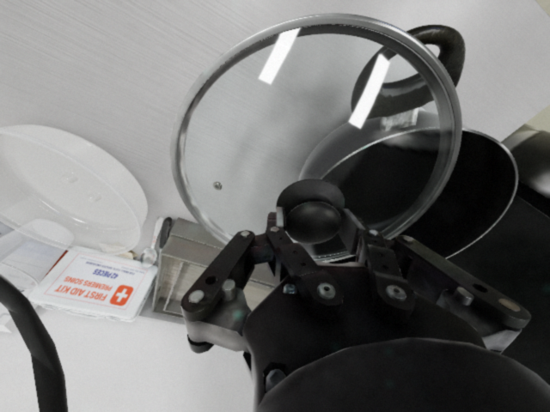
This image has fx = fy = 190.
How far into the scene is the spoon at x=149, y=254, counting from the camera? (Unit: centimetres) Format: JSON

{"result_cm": 48.8}

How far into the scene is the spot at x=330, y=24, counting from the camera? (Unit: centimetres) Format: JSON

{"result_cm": 10.9}

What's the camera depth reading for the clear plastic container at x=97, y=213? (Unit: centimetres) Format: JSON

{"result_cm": 40.2}

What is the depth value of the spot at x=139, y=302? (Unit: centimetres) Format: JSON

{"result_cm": 45.6}

